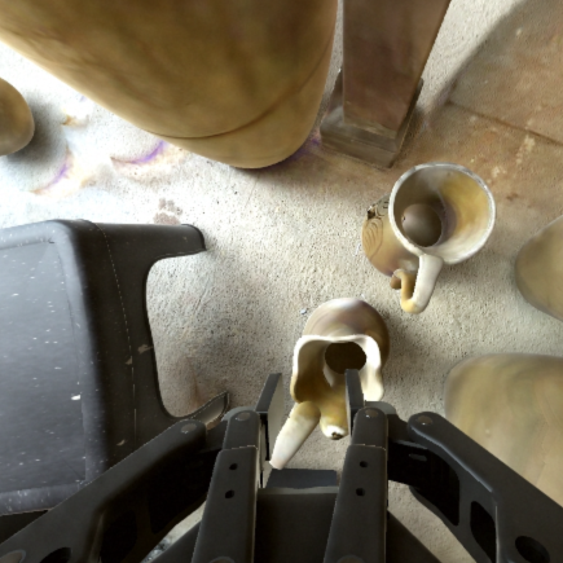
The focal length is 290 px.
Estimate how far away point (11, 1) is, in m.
0.184
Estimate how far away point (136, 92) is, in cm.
27.5
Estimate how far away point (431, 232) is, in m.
0.577
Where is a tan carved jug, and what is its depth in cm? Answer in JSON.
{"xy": [397, 232], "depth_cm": 35.7}
